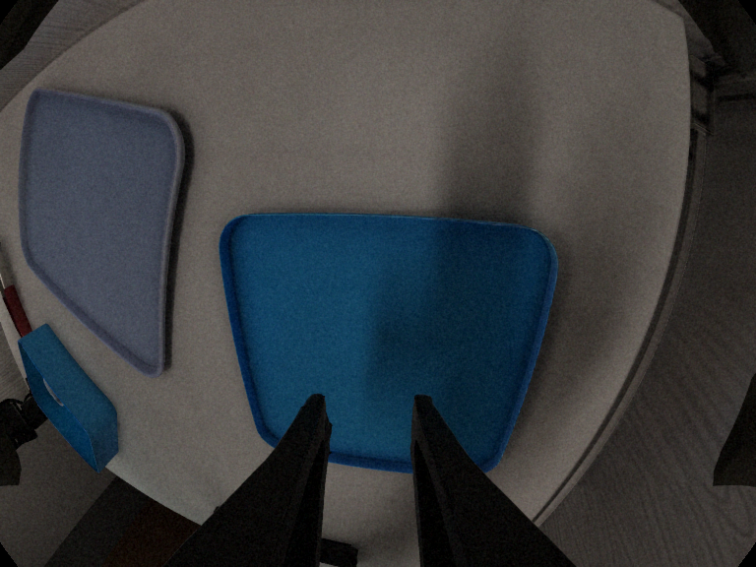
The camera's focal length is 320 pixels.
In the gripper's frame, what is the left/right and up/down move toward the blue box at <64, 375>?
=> 39.8 centimeters left, 14.6 centimeters down.
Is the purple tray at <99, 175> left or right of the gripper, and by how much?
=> 21.8 centimeters left.
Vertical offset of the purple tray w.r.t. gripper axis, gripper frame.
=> 6.9 centimeters up.
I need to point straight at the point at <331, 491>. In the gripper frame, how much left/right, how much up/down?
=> 4.0 centimeters left, 21.3 centimeters down.
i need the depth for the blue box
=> 24.9 centimeters.
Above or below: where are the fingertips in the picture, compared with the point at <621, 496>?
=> Above.
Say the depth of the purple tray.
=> 17.3 centimeters.
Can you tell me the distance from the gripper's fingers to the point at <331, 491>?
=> 22.4 centimeters.
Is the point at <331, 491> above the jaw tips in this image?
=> No.
